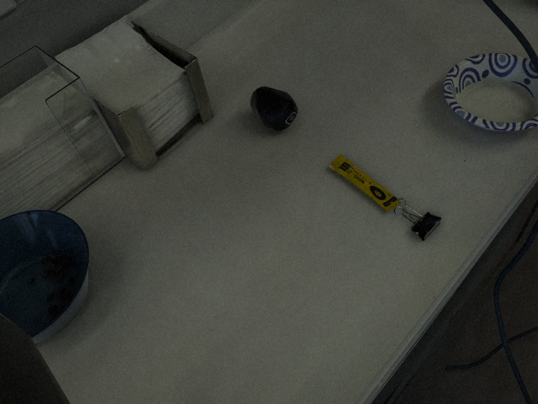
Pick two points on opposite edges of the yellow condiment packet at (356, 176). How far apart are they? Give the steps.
Actual size ≈ 10.6 cm
Endpoints: (334, 159), (394, 207)
Size in the image = √((394 - 334)² + (207 - 159)²) = 77 px
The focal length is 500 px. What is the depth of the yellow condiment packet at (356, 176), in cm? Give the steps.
Distance = focal length · actual size / size in the image = 500 · 10.6 / 77 = 68.8 cm
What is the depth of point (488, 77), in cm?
73.1
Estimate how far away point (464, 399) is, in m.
1.284
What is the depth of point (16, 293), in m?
0.623
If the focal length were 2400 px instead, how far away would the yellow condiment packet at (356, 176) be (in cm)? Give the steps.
Distance = focal length · actual size / size in the image = 2400 · 10.6 / 77 = 330.4 cm
